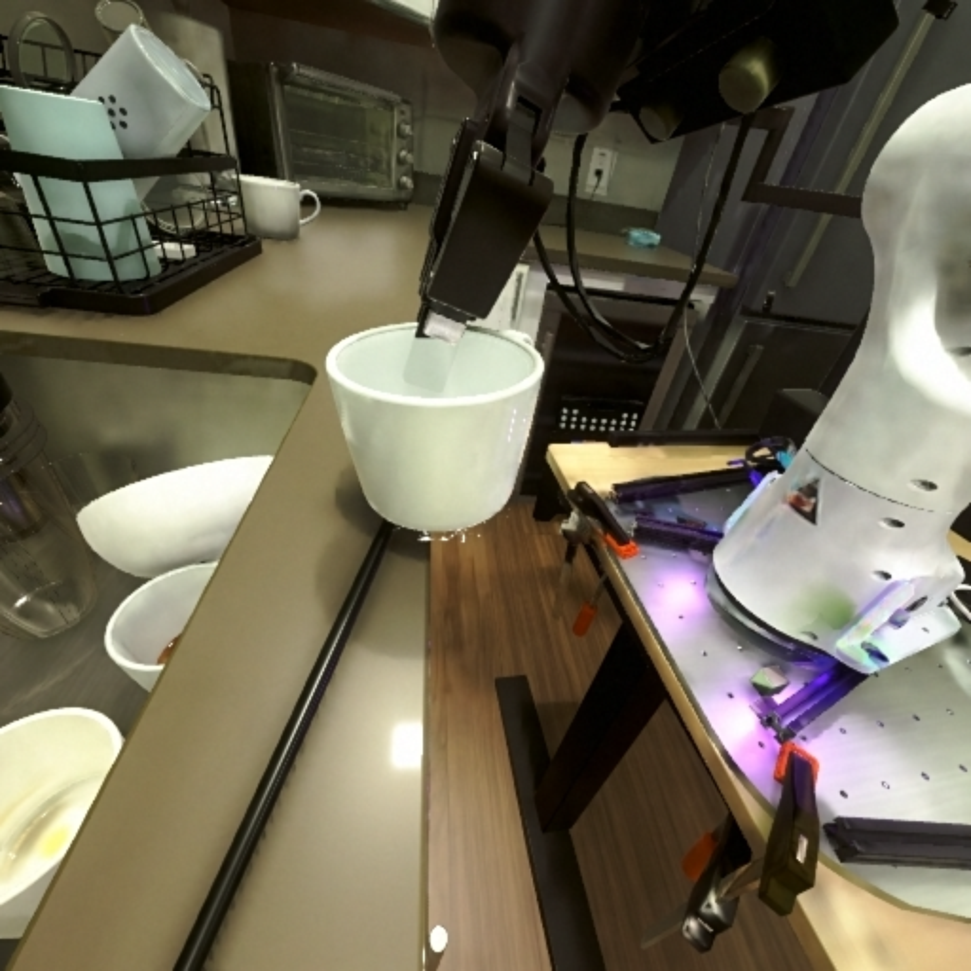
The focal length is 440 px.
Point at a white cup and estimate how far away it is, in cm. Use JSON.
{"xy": [433, 471], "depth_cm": 16.8}
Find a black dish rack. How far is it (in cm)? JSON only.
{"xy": [84, 291], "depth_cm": 38.9}
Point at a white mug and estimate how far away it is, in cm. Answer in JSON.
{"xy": [268, 220], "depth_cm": 74.6}
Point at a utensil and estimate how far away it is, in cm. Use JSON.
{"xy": [194, 956], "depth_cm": 10.0}
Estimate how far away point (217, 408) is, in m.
0.408
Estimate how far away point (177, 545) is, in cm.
31.9
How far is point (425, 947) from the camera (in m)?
0.111
